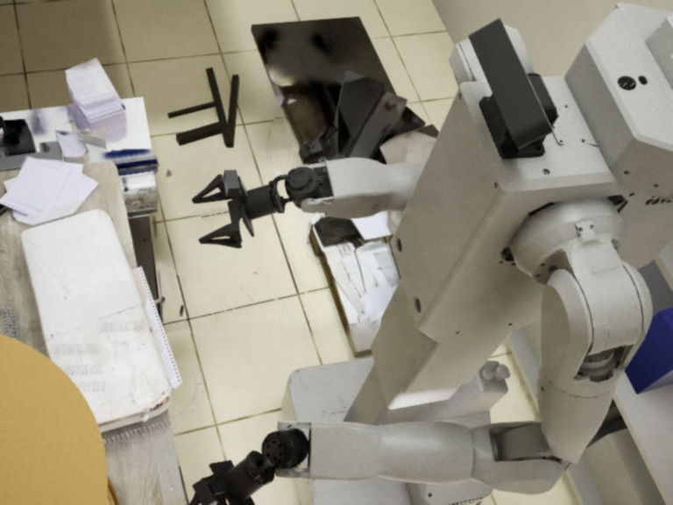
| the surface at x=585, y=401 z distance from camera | 1.09m |
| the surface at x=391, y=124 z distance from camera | 2.90m |
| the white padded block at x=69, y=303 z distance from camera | 1.49m |
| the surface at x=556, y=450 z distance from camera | 1.23m |
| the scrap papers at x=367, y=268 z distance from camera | 2.61m |
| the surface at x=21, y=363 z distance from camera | 1.08m |
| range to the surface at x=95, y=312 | 1.49m |
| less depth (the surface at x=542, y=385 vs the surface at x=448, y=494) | the surface at x=542, y=385 |
